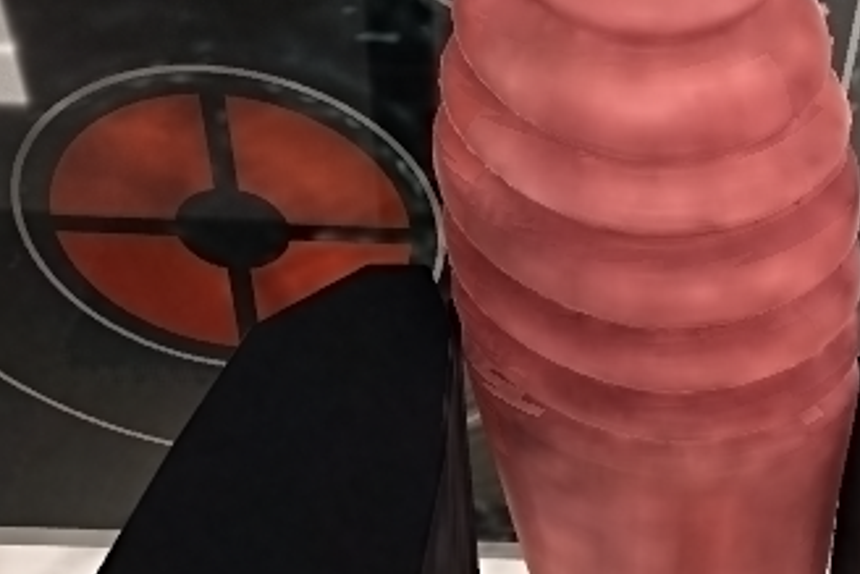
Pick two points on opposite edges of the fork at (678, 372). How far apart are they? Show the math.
Actual size ≈ 2.1 cm
Edge pixels: (469, 379), (859, 367)
Size in the image = sqrt((859 - 469)^2 + (379 - 367)^2) = 390 px
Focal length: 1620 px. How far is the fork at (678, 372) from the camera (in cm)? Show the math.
Distance from the camera = focal length * actual size / size in the image = 1620 * 2.1 / 390 = 8.7 cm
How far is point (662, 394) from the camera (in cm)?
8.2
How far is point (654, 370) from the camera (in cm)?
8.0
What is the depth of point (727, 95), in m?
0.073
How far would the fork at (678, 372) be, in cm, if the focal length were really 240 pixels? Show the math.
Distance from the camera = focal length * actual size / size in the image = 240 * 2.1 / 390 = 1.3 cm
